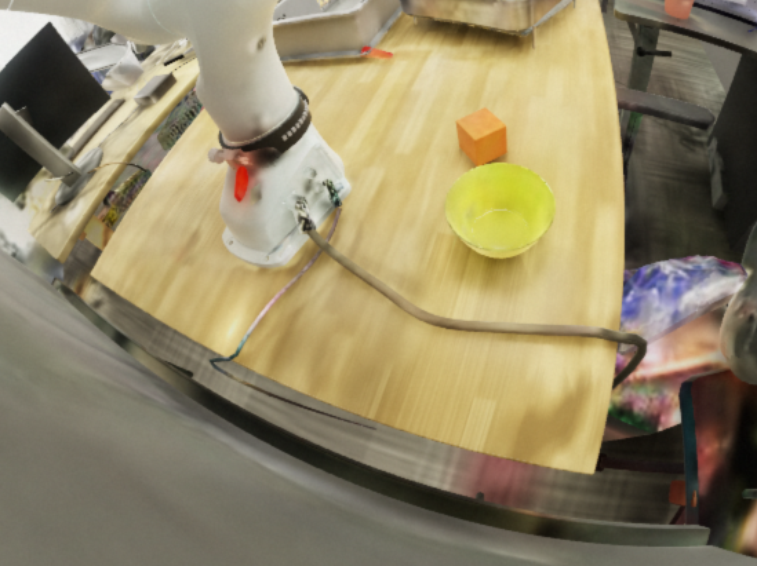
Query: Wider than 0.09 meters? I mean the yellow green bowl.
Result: Yes
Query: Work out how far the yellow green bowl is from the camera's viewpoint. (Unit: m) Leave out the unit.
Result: 0.454
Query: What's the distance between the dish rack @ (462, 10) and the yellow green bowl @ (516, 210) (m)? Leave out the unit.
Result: 0.435
